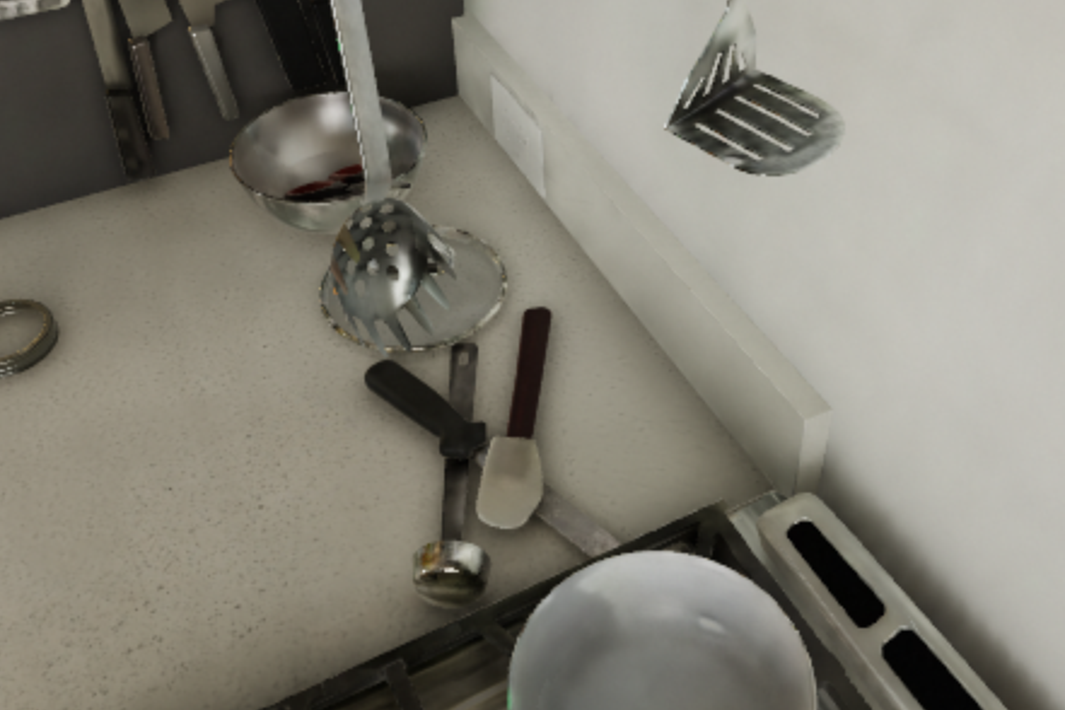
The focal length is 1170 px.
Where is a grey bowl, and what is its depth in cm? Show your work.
Location: (662, 643)
Edge pixels: (507, 708), (816, 708)
Apparent size = 816 - 507 = 309 px
Actual size: about 18.0 cm
Distance from the camera = focal length * actual size / apparent size = 1170 * 18.0 / 309 = 68.2 cm
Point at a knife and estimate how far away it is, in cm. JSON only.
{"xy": [97, 1], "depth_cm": 110.6}
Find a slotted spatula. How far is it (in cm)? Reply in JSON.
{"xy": [699, 109], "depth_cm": 61.4}
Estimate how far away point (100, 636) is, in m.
0.823
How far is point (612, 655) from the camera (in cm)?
75.1
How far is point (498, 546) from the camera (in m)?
0.878
